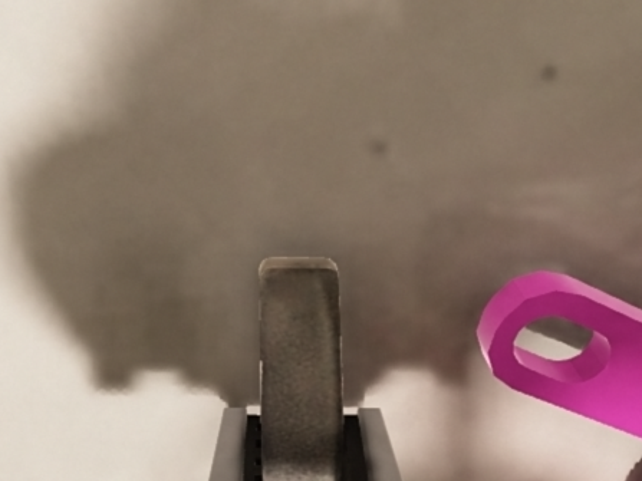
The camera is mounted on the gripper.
does pixel [236, 414] sit further than 30 centimeters away from the lens
Yes or no?
=> no
What's the distance to pixel [277, 332] from the camera position in cm? Tell me briefly.
=> Approximately 12.0 centimeters.
distance camera pixel [490, 322]
Answer in cm. Tell me briefly.
=> Approximately 13.0 centimeters.
Checking: how far is pixel [276, 461] from my camera right now in cm? Tell me briefly.
=> Depth: 13.4 centimeters.
What's the range from the camera to pixel [289, 313] in cm? Tell me briefly.
=> The camera is 11.9 centimeters from pixel [289, 313].
